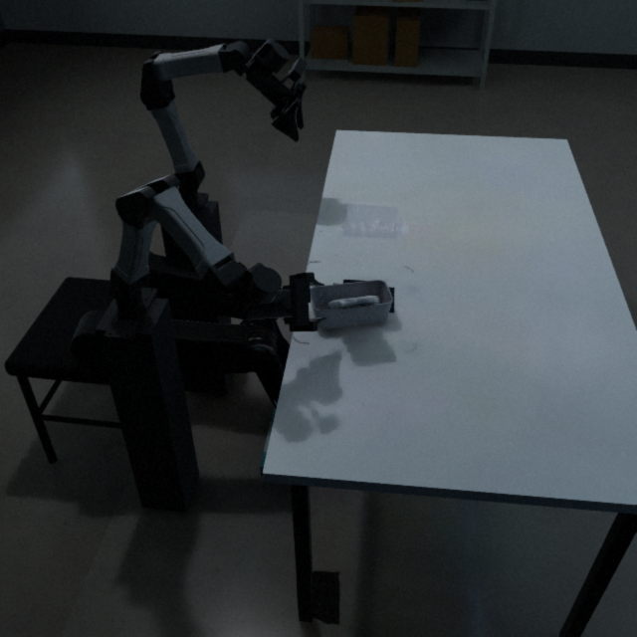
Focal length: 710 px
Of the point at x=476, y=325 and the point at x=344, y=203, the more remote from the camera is the point at x=344, y=203.
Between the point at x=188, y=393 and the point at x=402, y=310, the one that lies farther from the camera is the point at x=188, y=393.
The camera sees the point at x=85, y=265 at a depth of three hundred eighteen centimetres.
